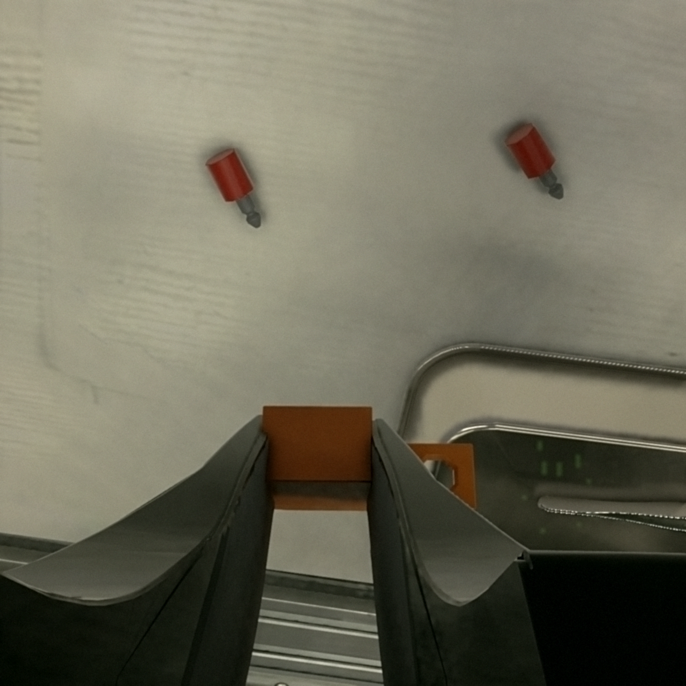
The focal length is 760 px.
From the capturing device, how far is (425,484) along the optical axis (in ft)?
0.358

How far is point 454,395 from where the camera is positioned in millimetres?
323

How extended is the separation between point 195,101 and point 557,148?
0.138m

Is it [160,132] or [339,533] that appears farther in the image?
[339,533]

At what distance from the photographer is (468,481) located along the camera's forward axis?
0.523 ft

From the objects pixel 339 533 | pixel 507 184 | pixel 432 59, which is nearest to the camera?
pixel 432 59

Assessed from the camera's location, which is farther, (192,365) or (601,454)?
(192,365)

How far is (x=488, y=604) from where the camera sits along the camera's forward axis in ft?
0.147

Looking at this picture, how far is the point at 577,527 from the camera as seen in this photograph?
0.334 m

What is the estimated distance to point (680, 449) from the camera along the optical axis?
1.025ft

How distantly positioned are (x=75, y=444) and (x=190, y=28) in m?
0.205

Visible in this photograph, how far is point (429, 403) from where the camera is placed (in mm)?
333

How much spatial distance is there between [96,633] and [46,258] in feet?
0.944

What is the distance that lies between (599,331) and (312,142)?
149 millimetres

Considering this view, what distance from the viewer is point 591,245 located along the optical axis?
31.3 cm

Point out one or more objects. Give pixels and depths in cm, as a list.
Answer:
- metal utensil [651, 512]: 32.0 cm
- tack [531, 150]: 28.0 cm

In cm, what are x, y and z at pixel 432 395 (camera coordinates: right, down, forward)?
(3.9, 2.3, 33.3)

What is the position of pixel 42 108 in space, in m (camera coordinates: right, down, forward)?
(-0.113, -0.088, 0.286)
